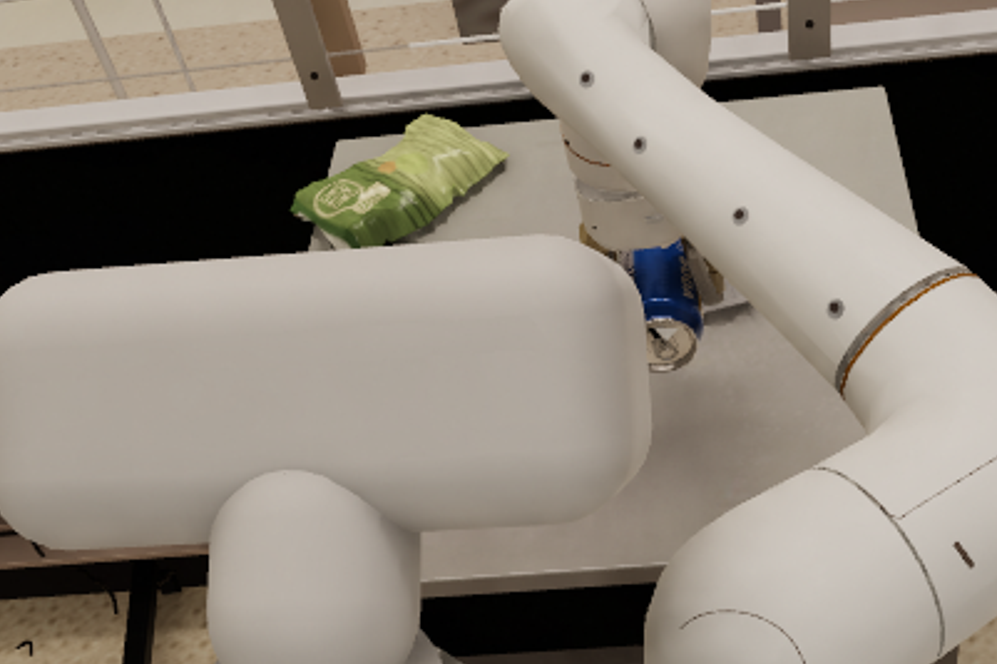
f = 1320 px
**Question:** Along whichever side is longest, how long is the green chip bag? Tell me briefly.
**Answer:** The estimated length of the green chip bag is 0.18 m.

